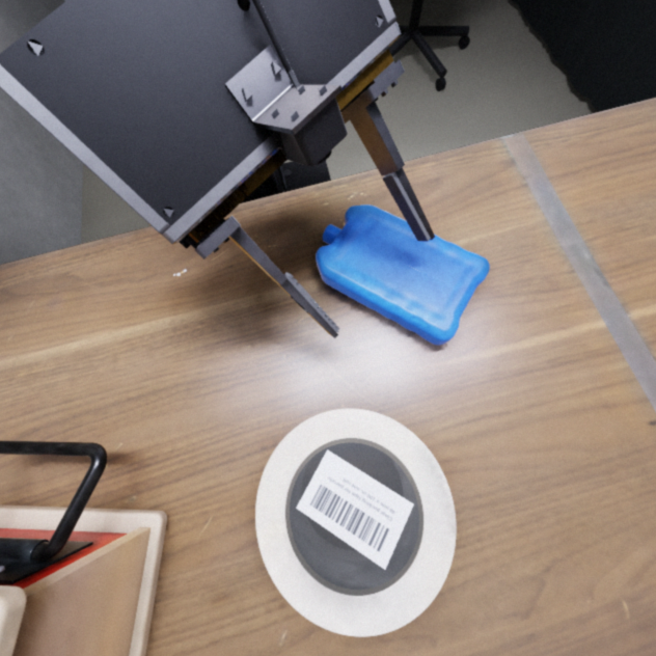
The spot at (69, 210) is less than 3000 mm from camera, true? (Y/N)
Y.

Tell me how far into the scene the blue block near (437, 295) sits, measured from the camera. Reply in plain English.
Maybe 229 mm.

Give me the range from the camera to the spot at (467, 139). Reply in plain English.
Roughly 1423 mm from the viewpoint.

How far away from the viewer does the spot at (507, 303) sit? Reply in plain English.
252 mm or so.

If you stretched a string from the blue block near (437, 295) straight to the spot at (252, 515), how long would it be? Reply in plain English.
roughly 222 mm

